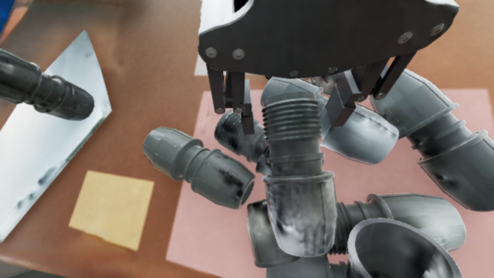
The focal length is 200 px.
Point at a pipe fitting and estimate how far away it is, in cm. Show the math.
Position in the image: (313, 190)
Opposite edges: (285, 93), (311, 257)
Span in the image = √((311 − 285)² + (257 − 93)²) = 166 px
Real span ≈ 9.6 cm
Distance = focal length × real span ÷ span in the image = 200 × 9.6 ÷ 166 = 11.6 cm
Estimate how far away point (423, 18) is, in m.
0.067
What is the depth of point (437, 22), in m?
0.069
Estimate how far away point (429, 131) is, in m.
0.153
